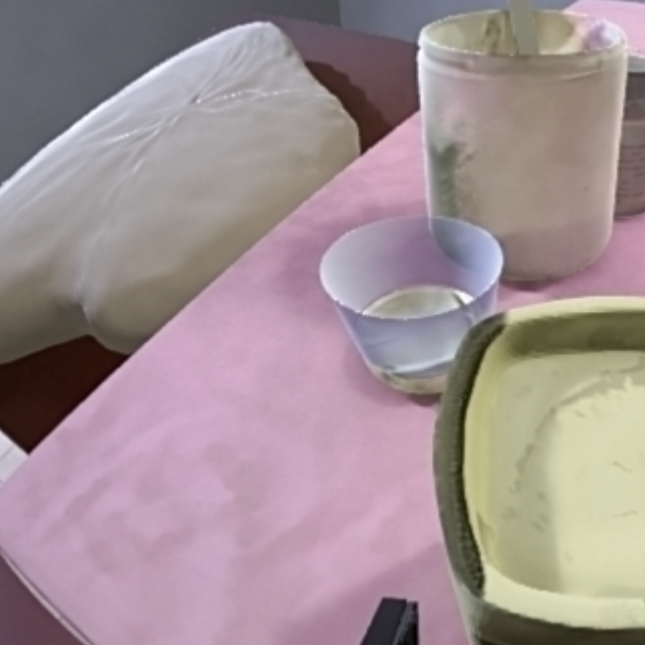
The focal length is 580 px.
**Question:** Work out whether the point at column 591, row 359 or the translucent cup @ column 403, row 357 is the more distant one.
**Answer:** translucent cup @ column 403, row 357

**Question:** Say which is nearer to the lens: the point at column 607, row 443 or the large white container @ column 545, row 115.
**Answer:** point at column 607, row 443

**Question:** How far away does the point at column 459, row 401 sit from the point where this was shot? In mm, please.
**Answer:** 123

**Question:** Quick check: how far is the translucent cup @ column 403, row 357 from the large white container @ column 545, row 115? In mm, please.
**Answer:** 125

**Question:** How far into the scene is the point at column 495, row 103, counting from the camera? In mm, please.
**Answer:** 238

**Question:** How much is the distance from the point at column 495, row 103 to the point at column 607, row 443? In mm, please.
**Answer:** 176

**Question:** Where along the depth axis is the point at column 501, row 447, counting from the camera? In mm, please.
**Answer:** 124

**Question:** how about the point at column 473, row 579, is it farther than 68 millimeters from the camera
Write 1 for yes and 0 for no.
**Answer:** 1

